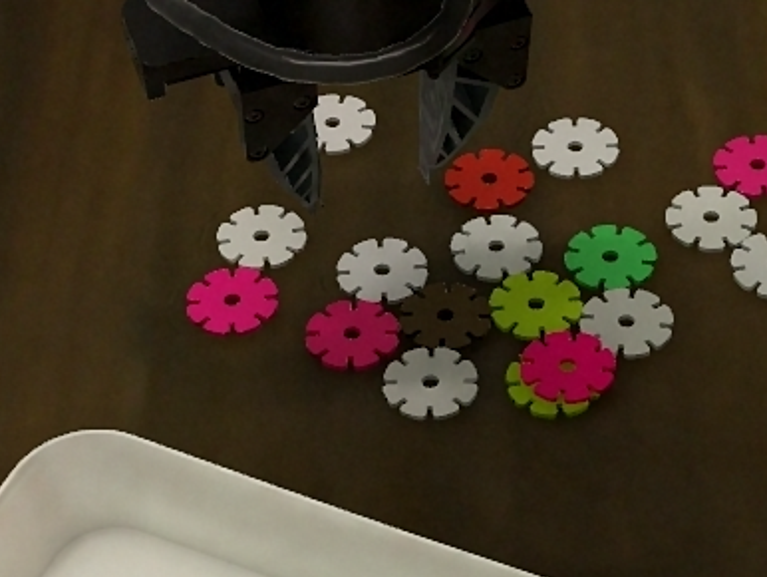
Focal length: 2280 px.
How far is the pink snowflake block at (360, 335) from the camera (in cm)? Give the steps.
Actual size ≈ 2.6 cm
Edge pixels: (320, 335), (395, 335)
Size in the image = 395 - 320 = 75 px
Depth = focal length * actual size / size in the image = 2280 * 2.6 / 75 = 79.0 cm
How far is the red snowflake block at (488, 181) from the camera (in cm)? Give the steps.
Actual size ≈ 3.3 cm
Edge pixels: (445, 181), (534, 181)
Size in the image = 534 - 445 = 89 px
Depth = focal length * actual size / size in the image = 2280 * 3.3 / 89 = 84.5 cm
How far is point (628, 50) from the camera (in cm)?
87.8
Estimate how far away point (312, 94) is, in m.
0.665
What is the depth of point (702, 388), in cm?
76.1
